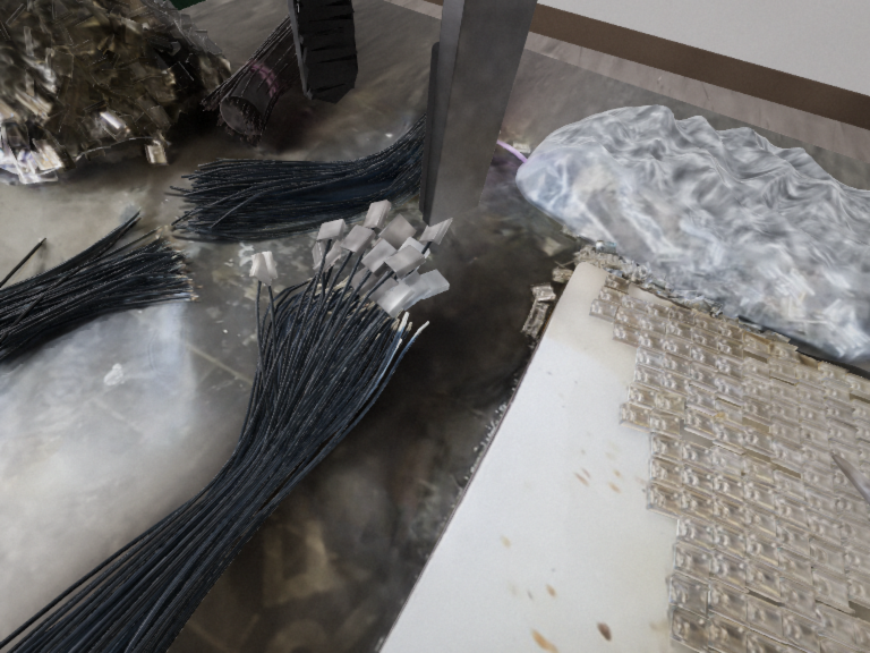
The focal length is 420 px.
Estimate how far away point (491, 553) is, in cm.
19.2
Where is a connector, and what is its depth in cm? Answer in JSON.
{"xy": [668, 472], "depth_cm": 21.9}
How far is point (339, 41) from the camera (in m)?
0.148
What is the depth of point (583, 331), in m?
0.266
